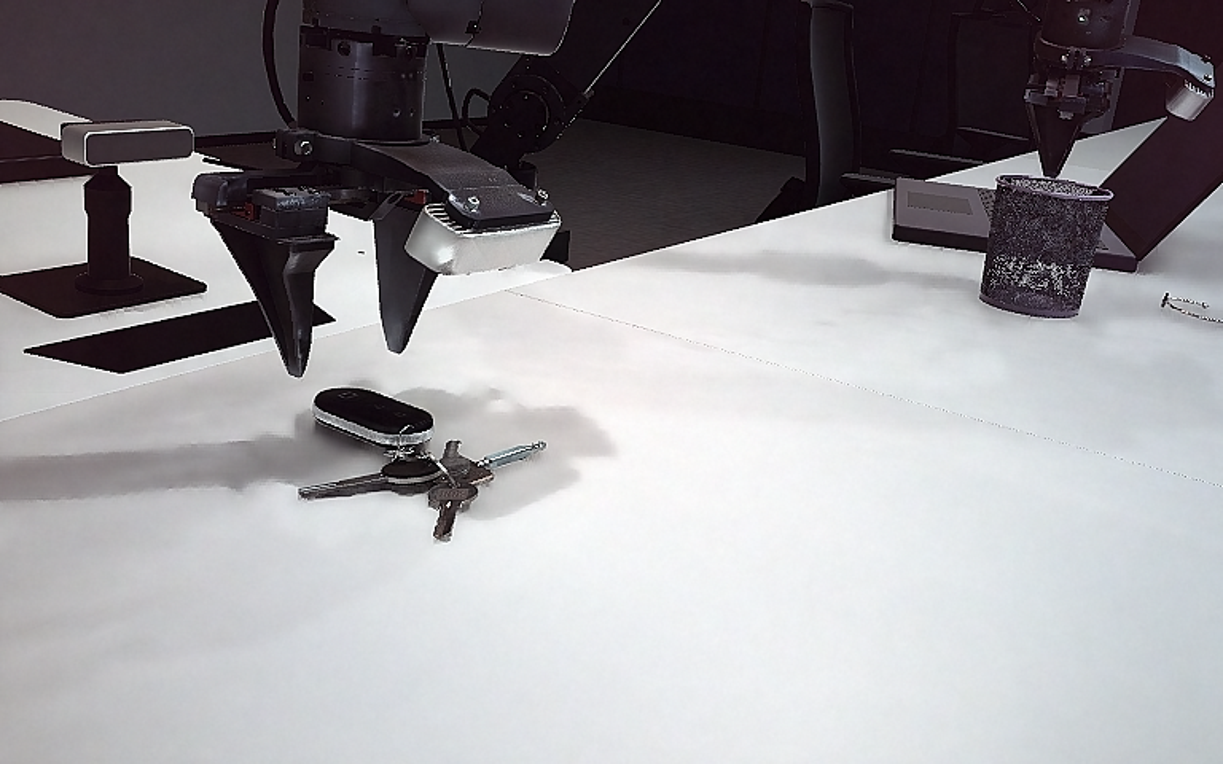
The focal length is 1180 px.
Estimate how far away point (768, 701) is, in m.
0.399
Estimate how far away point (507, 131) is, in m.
0.906
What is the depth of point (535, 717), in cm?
37.8
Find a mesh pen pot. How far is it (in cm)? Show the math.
Pixel: (1013, 301)
Edges: (989, 239), (1093, 254)
Size in pixels = √((1093 − 989)² + (254 − 239)²) = 105 px
Actual size ≈ 8.3 cm
Depth = focal length × actual size / size in pixels = 1180 × 8.3 / 105 = 93.3 cm
